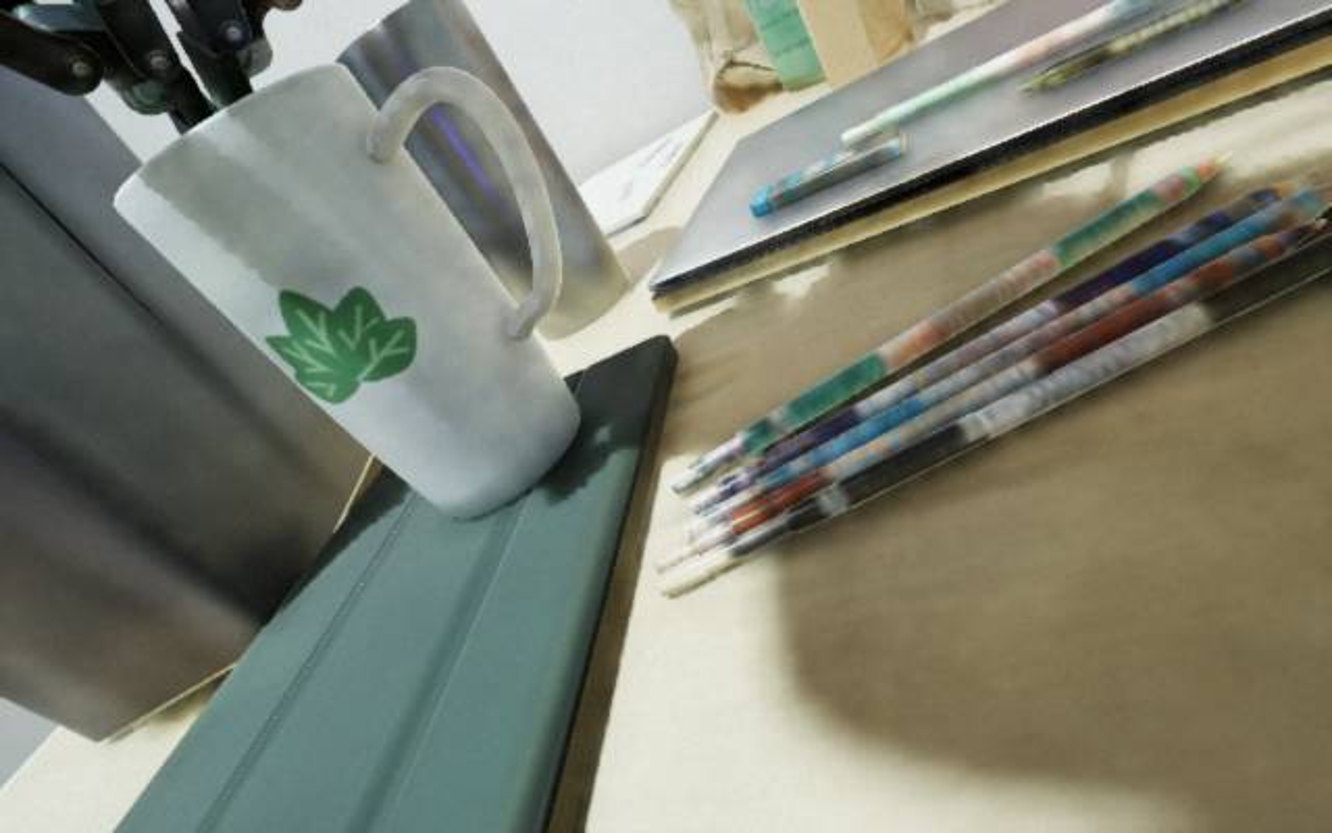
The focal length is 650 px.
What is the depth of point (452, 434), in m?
0.230
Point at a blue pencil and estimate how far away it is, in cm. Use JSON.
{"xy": [1014, 352], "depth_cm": 17.4}
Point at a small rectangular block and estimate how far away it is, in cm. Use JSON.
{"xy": [866, 150], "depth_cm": 29.3}
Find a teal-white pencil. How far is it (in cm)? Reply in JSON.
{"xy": [769, 434], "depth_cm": 20.9}
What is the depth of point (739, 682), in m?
0.149
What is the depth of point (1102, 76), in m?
0.245
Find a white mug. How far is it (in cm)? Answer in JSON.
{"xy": [463, 407], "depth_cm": 22.8}
